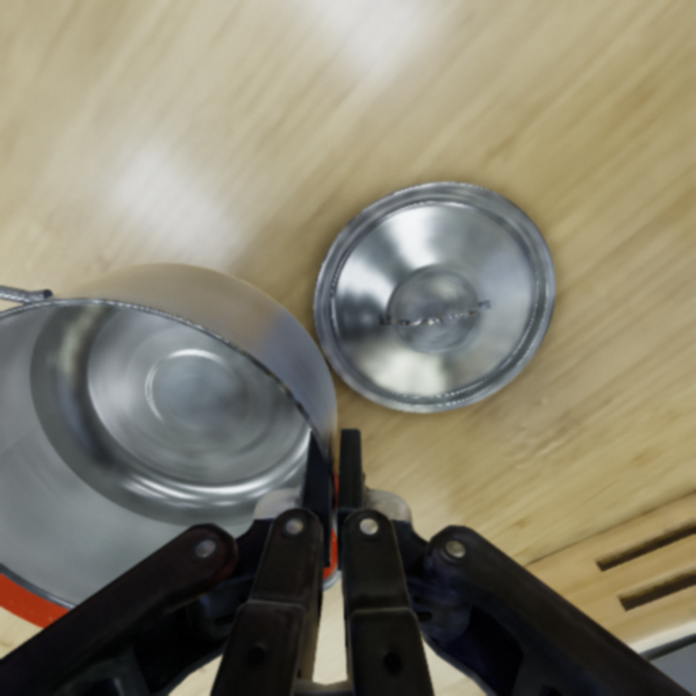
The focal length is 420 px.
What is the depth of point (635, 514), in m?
0.27
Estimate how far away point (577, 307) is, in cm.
21.8
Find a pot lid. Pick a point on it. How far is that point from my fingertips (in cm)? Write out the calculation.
Where the fingertips would meet: at (336, 449), depth ~ 14.1 cm
Pot lid: at (451, 326), depth ~ 21.8 cm
Forward = object depth - fingertip depth = 21.8 - 14.1 = 7.7 cm
Right of the fingertips ~ 5.8 cm
Down from the fingertips ~ -4.5 cm
Distance = sqrt(forward**2 + right**2 + down**2) = sqrt(7.7**2 + 5.8**2 + (-4.5)**2) = 10.6 cm
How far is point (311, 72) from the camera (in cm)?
17.8
